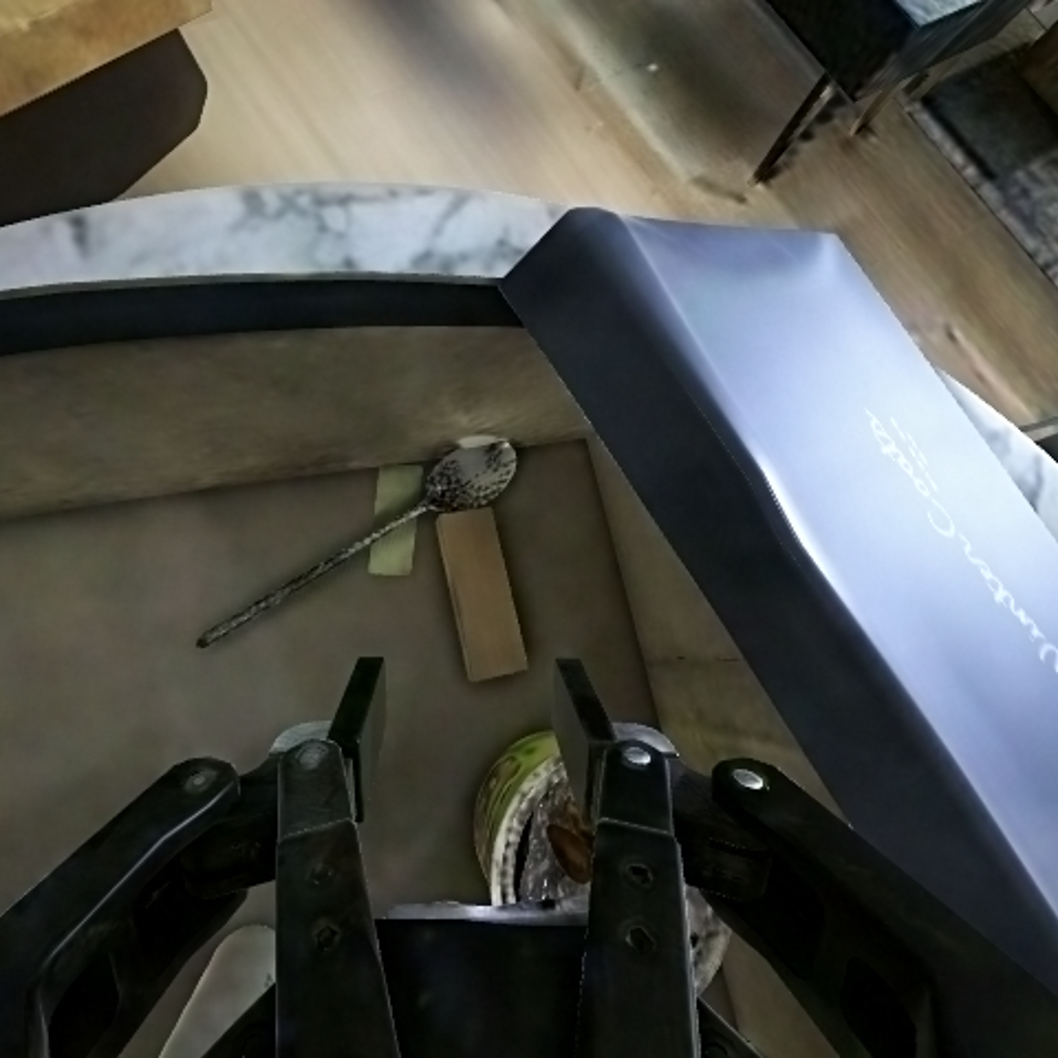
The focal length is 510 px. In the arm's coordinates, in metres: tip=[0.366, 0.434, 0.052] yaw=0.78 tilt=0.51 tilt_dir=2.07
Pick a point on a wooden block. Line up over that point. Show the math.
Wooden block: pixel (470, 602)
Where the gripper would land: (433, 670)
Error right in the image ≈ 0.015 m
Error up in the image ≈ 0.029 m
Image right, in the arm's axes = (cos(yaw), sin(yaw)) = (cos(0.78), sin(0.78)) = (0.711, 0.703)
Image up, in the arm's axes = (-sin(yaw), cos(yaw)) = (-0.703, 0.711)
Move = error right × image right + error up × image up = 0.015 × (0.711, 0.703) + 0.029 × (-0.703, 0.711) = (-0.010, 0.031) m
Goal = tip + move = (0.366, 0.434) + (-0.010, 0.031) = (0.356, 0.465) m
Length of the move = √((-0.010)² + 0.031²) = 0.033 m
Lined up before moving (within 0.02 m)? 0.033 ≥ 0.02, so no
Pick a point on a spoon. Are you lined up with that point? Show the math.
Spoon: pixel (455, 490)
Where the gripper would land: (433, 670)
Error right in the image ≈ 0.009 m
Error up in the image ≈ 0.085 m
Image right, in the arm's axes = (cos(yaw), sin(yaw)) = (cos(0.78), sin(0.78)) = (0.711, 0.703)
Image up, in the arm's axes = (-sin(yaw), cos(yaw)) = (-0.703, 0.711)
Move = error right × image right + error up × image up = 0.009 × (0.711, 0.703) + 0.085 × (-0.703, 0.711) = (-0.053, 0.067) m
Goal = tip + move = (0.366, 0.434) + (-0.053, 0.067) = (0.313, 0.501) m
Length of the move = √((-0.053)² + 0.067²) = 0.085 m
Lined up (within 0.02 m)? 0.085 ≥ 0.02, so no
